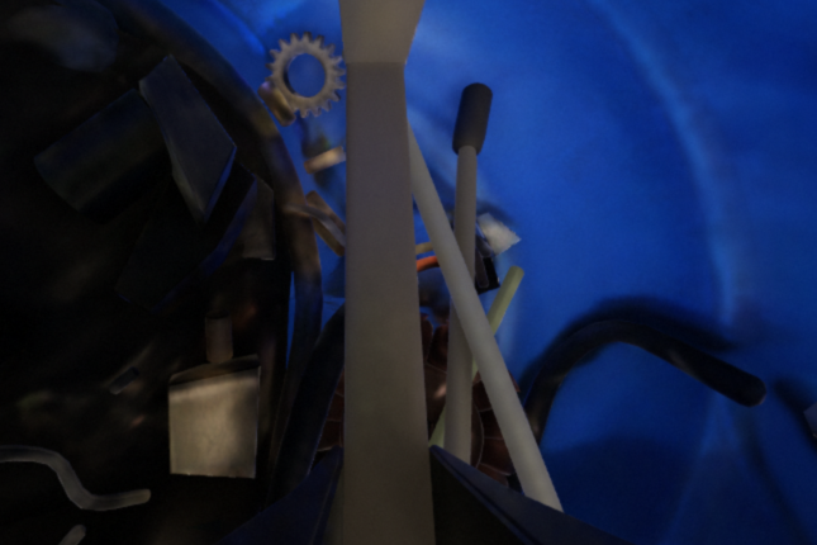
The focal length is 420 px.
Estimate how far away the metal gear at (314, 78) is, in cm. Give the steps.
True span ≈ 4.3 cm
Edge pixels: (278, 39), (335, 101)
Span in pixels = √((335 - 278)² + (101 - 39)²) = 84 px
Depth = focal length × true span / span in pixels = 420 × 4.3 / 84 = 21.5 cm
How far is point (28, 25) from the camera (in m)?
0.119
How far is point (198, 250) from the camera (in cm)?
12.7
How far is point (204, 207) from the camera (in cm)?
10.9
